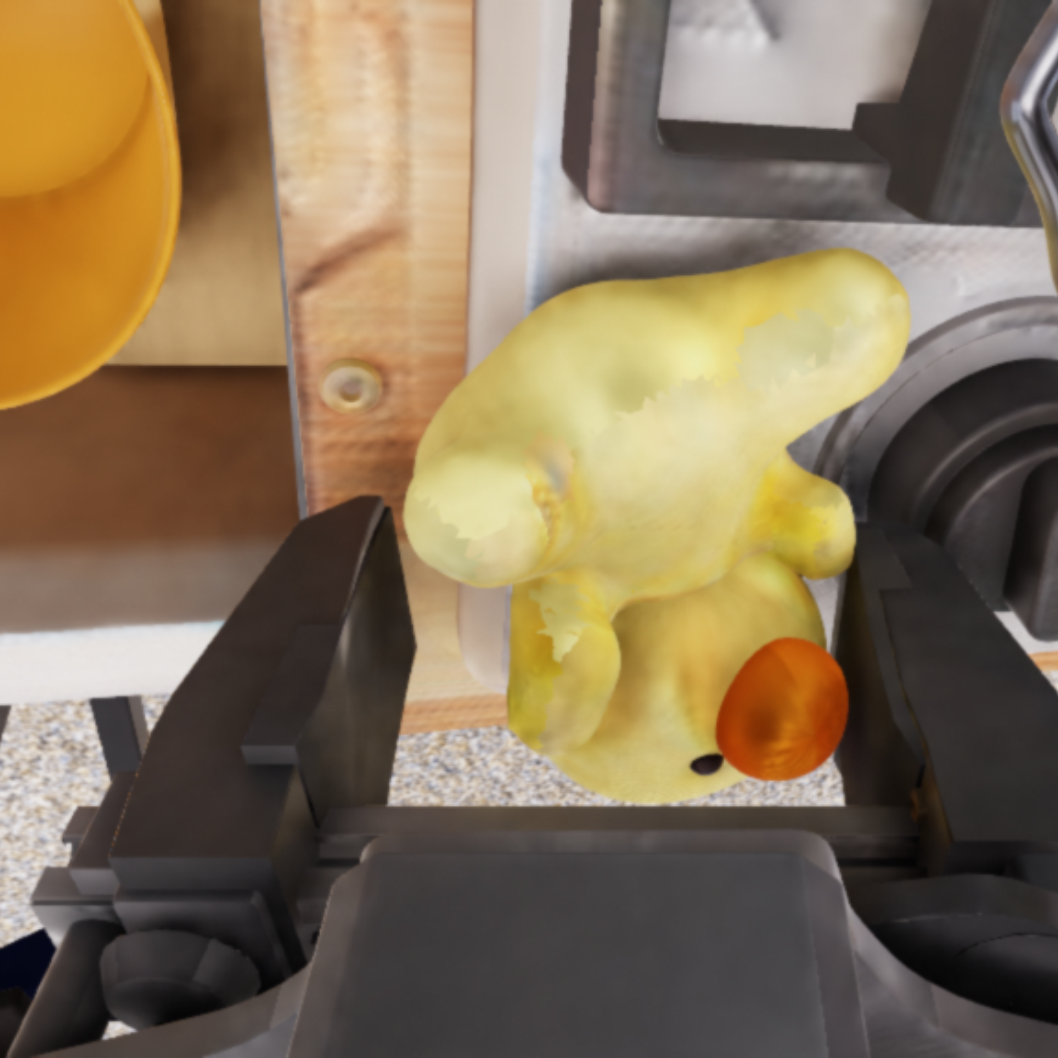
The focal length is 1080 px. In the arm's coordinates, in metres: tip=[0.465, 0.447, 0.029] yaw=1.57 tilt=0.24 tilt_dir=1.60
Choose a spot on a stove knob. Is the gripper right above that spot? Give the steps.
Stove knob: at (1007, 450)
Spot straight below the gripper: (613, 559)
Offset right in the image: about 0.045 m
Offset up in the image: about 0.016 m
Image right, in the arm's axes = (cos(yaw), sin(yaw)) = (cos(1.57), sin(1.57)) = (0.001, 1.000)
Image up, in the arm's axes = (-sin(yaw), cos(yaw)) = (-1.000, 0.001)
Move = offset right * image right + offset up * image up = 0.045 * (0.001, 1.000) + 0.016 * (-1.000, 0.001) = (-0.016, 0.045) m
Target = tip + move = (0.465, 0.447) + (-0.016, 0.045) = (0.449, 0.492) m
Distance to move = sqrt((-0.016)^2 + 0.045^2) = 0.048 m
Lined up (within 0.02 m)? 0.048 >= 0.02, so no
